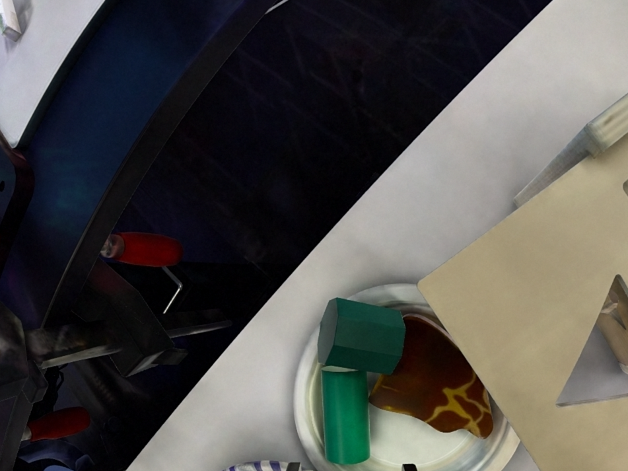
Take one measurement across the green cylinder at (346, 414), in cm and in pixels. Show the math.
Actual size ≈ 2.9 cm
Opposite edges: (322, 415), (369, 414)
Size in pixels = √((369 − 322)² + (415 − 414)²) = 47 px
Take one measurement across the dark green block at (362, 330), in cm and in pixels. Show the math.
Actual size ≈ 3.7 cm
Opposite edges: (356, 369), (367, 303)
Size in pixels = √((367 − 356)² + (369 − 303)²) = 67 px
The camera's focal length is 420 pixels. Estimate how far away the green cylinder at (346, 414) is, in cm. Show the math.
Depth = focal length × actual size ÷ size in pixels = 420 × 2.9 ÷ 47 = 25.9 cm
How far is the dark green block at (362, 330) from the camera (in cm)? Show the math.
Depth = focal length × actual size ÷ size in pixels = 420 × 3.7 ÷ 67 = 23.2 cm
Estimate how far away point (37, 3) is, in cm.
15.2
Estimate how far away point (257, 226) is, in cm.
109.1
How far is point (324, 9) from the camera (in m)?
1.054
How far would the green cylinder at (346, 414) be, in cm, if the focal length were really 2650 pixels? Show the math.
Depth = focal length × actual size ÷ size in pixels = 2650 × 2.9 ÷ 47 = 163.5 cm
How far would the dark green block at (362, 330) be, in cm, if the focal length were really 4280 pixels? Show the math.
Depth = focal length × actual size ÷ size in pixels = 4280 × 3.7 ÷ 67 = 236.4 cm
